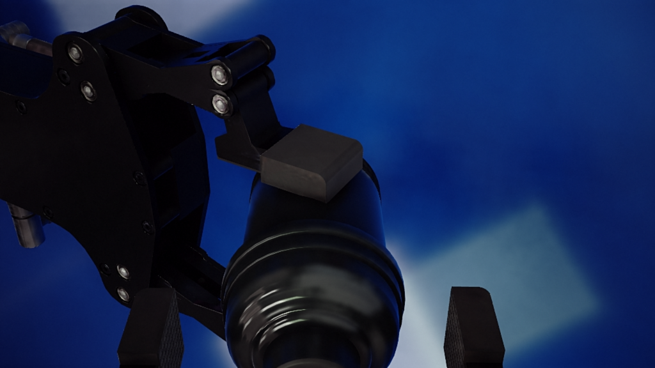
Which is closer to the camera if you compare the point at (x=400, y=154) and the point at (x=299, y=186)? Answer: the point at (x=299, y=186)
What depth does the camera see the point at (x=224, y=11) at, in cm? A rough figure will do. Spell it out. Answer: thirty centimetres
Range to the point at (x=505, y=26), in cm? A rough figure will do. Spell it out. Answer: twenty-seven centimetres
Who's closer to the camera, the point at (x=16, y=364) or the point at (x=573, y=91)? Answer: the point at (x=573, y=91)
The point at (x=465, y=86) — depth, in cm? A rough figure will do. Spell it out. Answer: twenty-eight centimetres
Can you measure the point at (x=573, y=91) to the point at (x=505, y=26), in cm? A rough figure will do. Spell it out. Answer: four centimetres
